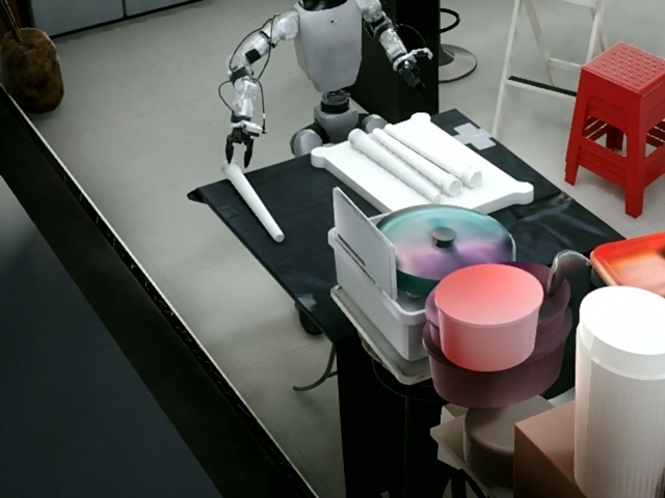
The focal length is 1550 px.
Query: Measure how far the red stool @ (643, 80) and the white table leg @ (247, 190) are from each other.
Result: Around 5.9 ft.
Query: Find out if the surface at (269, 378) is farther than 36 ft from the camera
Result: no
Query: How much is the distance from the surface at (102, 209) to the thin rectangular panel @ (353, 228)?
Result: Close to 8.1 ft.
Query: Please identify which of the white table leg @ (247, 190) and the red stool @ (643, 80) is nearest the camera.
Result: The white table leg is closest.
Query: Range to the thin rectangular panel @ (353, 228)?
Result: The depth is 12.2 ft.
